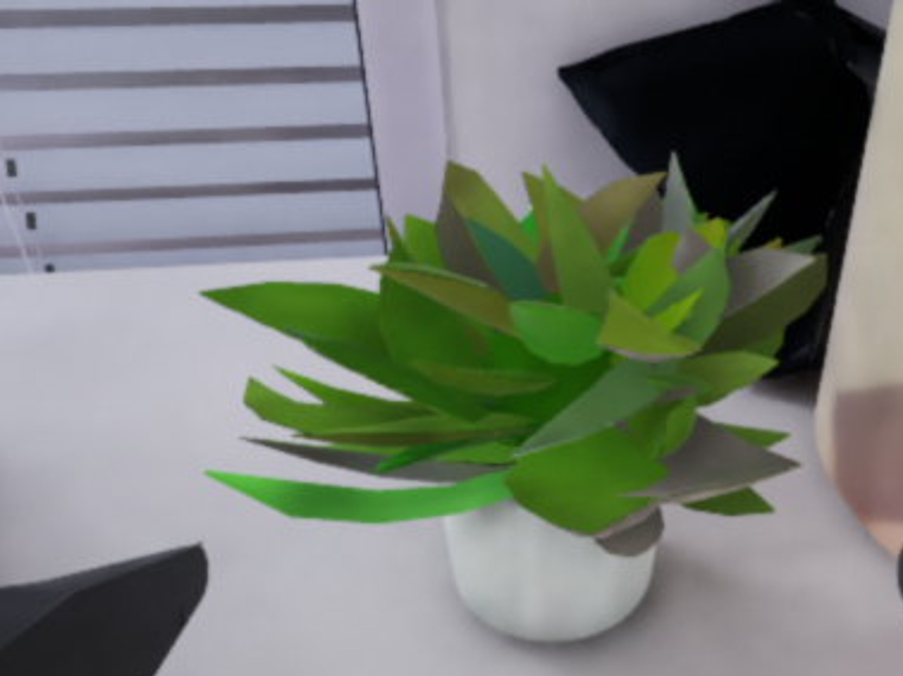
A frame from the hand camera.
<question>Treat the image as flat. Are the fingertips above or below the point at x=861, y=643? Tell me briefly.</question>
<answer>The fingertips appear above the point at x=861, y=643 in the image.</answer>
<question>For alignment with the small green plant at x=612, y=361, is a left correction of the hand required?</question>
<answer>No.</answer>
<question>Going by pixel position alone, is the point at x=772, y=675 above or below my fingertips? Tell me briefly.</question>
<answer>In the picture, the point at x=772, y=675 is below the fingertips.</answer>
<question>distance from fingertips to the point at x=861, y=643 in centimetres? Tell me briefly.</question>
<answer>That's about 10.6 centimetres.</answer>
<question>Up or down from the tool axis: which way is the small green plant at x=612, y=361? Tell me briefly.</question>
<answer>Shift up.</answer>
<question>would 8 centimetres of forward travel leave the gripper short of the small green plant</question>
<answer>No.</answer>
